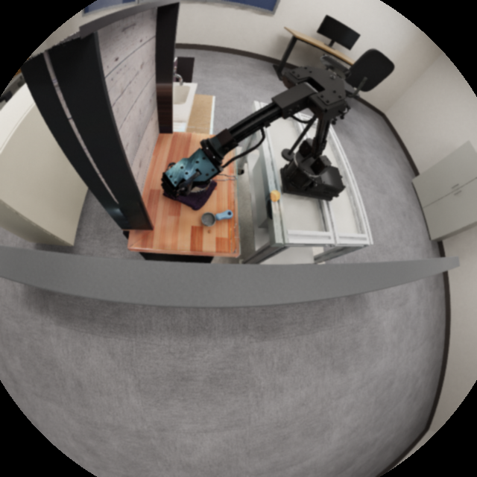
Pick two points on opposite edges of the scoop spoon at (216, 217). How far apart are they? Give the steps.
True span ~ 7.8 cm
Opposite edges: (201, 219), (232, 216)
Span in the image = sqrt((232 - 201)**2 + (219 - 216)**2) = 31 px
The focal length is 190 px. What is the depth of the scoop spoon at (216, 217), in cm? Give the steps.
Depth = focal length * true span / span in the image = 190 * 7.8 / 31 = 47.8 cm
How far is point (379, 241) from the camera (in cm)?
140.7
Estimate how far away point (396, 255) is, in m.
1.434
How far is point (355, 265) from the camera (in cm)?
28.7
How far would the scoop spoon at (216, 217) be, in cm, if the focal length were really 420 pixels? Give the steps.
Depth = focal length * true span / span in the image = 420 * 7.8 / 31 = 105.7 cm
